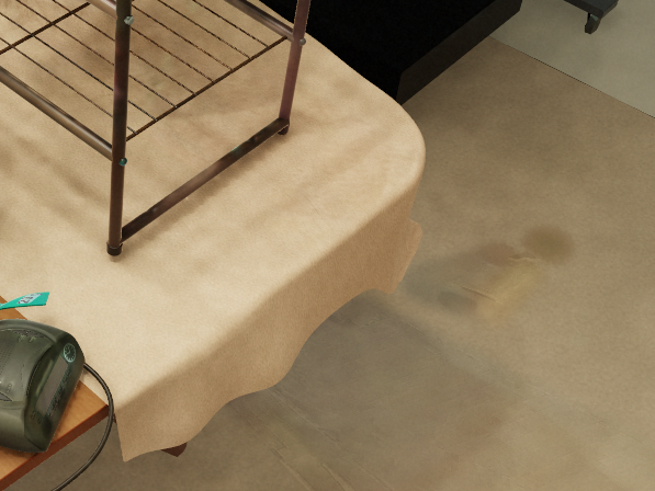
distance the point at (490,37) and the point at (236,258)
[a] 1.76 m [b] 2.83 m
a
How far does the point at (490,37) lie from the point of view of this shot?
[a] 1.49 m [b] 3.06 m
b
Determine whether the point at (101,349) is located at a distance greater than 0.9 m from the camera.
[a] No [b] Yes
b
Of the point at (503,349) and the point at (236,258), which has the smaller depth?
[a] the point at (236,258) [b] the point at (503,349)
a
